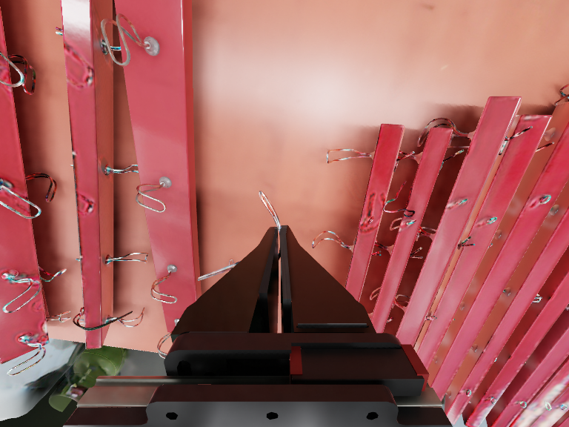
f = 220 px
To be level with the rail @ <484, 155>, the gripper must still advance 32 mm.
Taken left-right from the claw, the red bar @ <152, 23> is located 79 mm left.
According to the wrist camera, the rail @ <484, 155> sits relative to the claw's center line at 52 mm up.
The side offset from the fingertips to the rail @ <484, 155> works out to 139 mm right.
Seen from the wrist camera, the red bar @ <152, 23> sits off the gripper axis vertically, at 130 mm up.
Measured from the camera, the red bar @ <152, 23> is 139 mm away.
